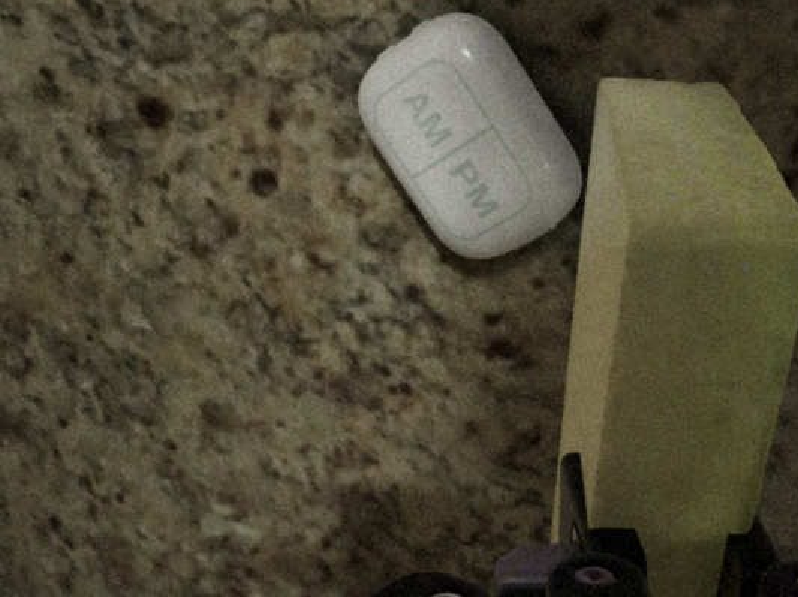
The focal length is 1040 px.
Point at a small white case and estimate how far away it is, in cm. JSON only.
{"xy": [524, 184], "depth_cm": 25.3}
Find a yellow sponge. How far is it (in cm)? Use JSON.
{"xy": [704, 362], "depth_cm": 12.8}
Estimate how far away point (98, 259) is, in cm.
35.7
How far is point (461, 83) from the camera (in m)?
0.249
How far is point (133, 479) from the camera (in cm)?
40.0
